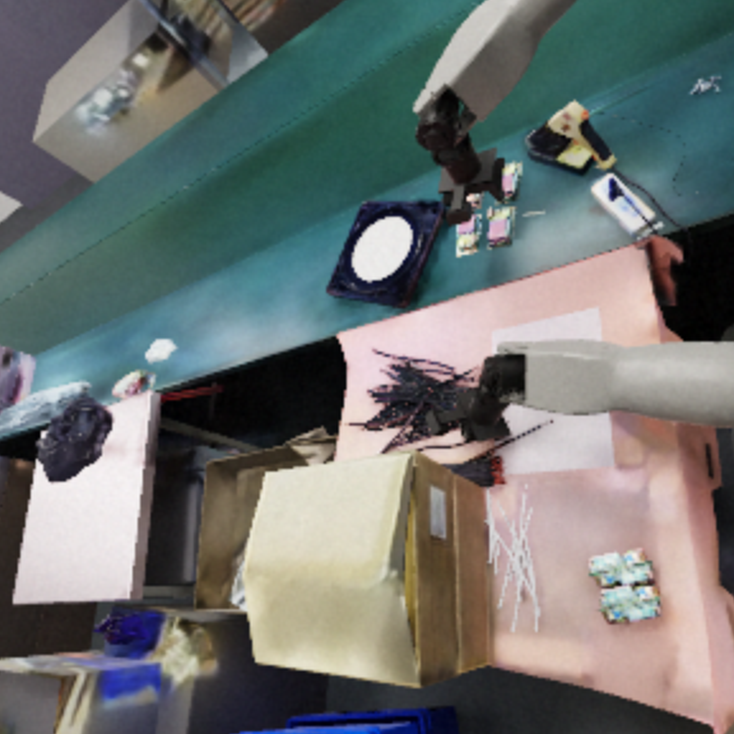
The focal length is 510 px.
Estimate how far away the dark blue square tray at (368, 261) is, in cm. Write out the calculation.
True size ≈ 26.2 cm
Edge pixels: (365, 303), (406, 201)
Size in pixels = √((406 - 365)² + (303 - 201)²) = 110 px
Depth = focal length · true size / size in pixels = 510 · 26.2 / 110 = 121.5 cm
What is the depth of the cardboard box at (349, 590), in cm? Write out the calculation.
True size ≈ 32.2 cm
Edge pixels: (349, 458), (349, 677)
Size in pixels = 677 - 458 = 219 px
Depth = focal length · true size / size in pixels = 510 · 32.2 / 219 = 75.0 cm
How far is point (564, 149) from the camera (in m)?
1.016
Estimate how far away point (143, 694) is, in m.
1.443
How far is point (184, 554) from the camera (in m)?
1.739
